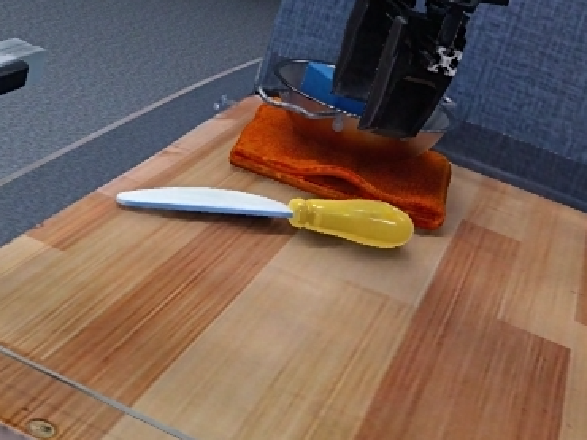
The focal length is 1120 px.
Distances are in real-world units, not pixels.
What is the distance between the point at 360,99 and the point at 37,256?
16.8cm

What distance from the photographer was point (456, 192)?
601 millimetres

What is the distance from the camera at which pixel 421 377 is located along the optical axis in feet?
1.30

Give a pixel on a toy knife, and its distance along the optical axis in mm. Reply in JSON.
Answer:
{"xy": [364, 223], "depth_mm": 479}

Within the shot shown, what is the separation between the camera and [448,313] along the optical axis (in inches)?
17.90

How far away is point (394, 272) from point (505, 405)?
3.69 inches

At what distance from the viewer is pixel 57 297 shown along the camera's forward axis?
368 mm

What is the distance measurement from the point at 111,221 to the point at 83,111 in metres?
1.98

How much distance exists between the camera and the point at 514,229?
575 mm

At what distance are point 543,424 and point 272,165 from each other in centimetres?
19.2

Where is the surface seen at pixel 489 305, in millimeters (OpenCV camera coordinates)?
(80, 35, 475)

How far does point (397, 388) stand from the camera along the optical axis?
385 millimetres

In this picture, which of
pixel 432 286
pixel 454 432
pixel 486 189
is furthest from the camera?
pixel 486 189

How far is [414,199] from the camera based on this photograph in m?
0.53

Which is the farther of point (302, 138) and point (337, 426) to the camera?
point (302, 138)

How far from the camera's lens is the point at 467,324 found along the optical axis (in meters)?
0.45

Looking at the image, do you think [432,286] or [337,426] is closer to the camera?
[337,426]

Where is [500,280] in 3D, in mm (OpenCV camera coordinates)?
(91, 26, 505)
